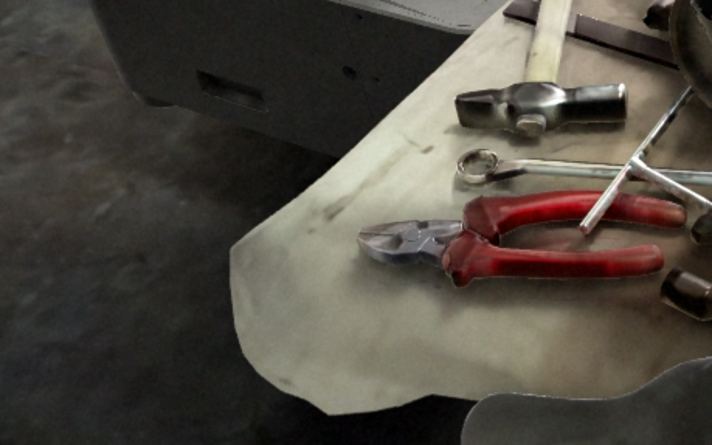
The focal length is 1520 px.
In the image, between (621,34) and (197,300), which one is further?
(197,300)

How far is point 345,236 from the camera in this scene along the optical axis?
35.54 inches

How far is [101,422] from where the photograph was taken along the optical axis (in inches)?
50.18

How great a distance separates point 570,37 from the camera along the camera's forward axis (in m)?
0.991

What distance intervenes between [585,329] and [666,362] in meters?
0.050

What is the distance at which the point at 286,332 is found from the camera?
88.1 cm

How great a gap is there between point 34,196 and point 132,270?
0.168m

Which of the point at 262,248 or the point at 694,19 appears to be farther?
the point at 262,248

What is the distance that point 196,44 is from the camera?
134.8cm

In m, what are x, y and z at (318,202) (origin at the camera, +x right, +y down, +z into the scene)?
(-0.022, -0.012, 0.929)

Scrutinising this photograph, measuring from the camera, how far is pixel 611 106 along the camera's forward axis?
2.966 feet

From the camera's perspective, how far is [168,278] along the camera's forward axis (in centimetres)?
138.1

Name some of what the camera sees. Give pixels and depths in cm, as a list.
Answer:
- silver ring wrench (503, 169): 89.8 cm
- wooden handled hammer (497, 112): 92.5 cm

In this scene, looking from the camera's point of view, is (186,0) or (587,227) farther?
(186,0)

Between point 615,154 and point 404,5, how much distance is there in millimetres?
311

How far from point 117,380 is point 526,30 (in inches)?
19.93

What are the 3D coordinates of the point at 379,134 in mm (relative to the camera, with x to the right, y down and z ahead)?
(15, -56, 965)

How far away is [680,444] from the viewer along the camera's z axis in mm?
720
